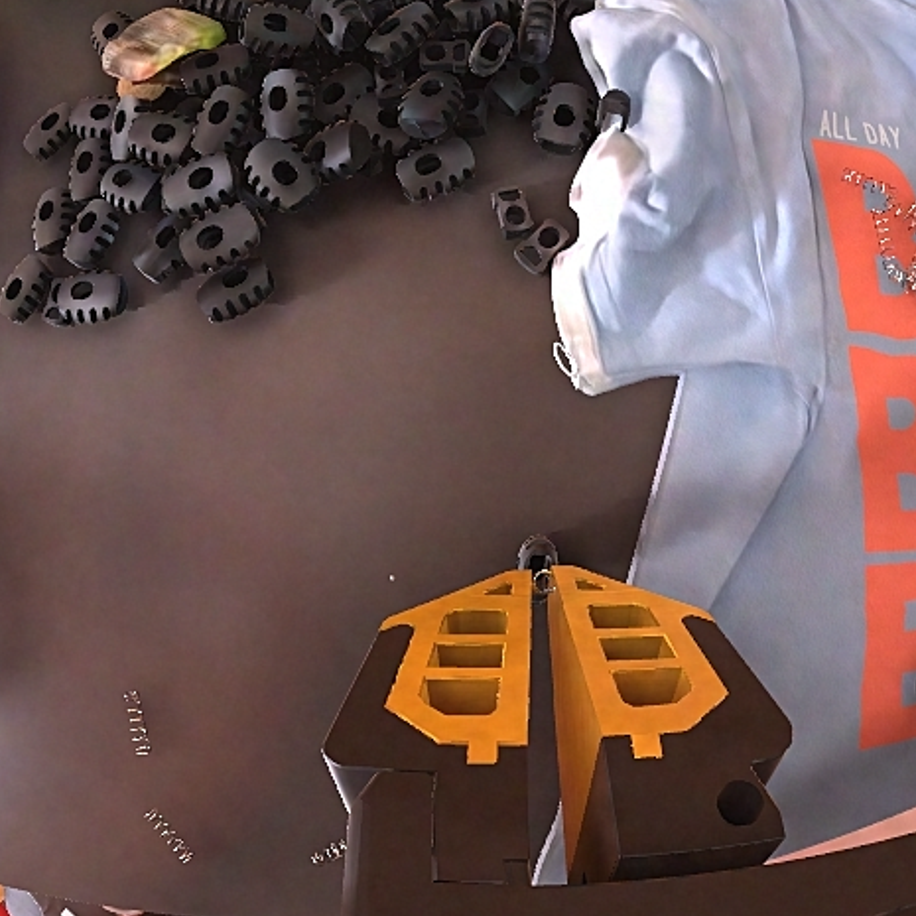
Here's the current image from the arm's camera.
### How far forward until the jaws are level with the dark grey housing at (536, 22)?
8.6 cm

